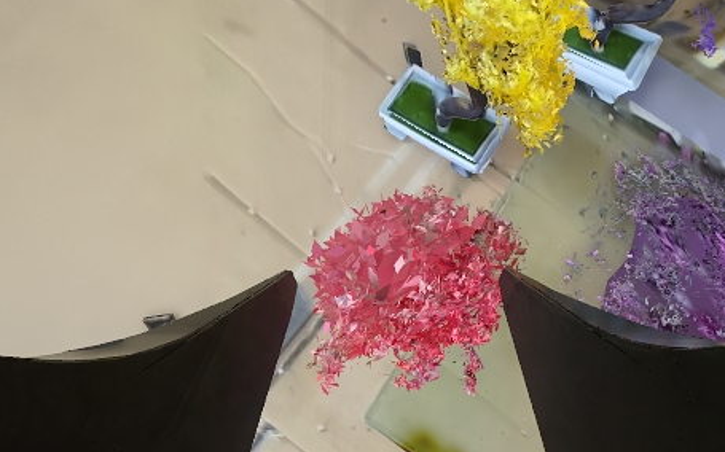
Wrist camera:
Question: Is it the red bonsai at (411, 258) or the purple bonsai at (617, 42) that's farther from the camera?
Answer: The purple bonsai

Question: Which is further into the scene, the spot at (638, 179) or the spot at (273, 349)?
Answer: The spot at (638, 179)

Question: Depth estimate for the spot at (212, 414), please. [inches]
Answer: ~3.9 inches

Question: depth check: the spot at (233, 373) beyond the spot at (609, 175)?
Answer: No

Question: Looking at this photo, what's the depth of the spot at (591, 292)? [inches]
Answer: ~11.9 inches

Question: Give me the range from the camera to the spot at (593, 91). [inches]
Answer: ~11.8 inches

